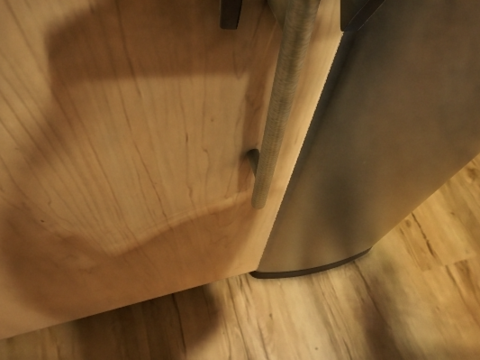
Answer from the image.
| side offset from the fingertips to the spot at (77, 258) | left by 167mm |
| TCP vertical move in camera frame for the spot at (77, 258) | down |
| the spot at (86, 194) lateral side relative to the gripper | left |
| tool tip to the spot at (268, 178) | 120mm |
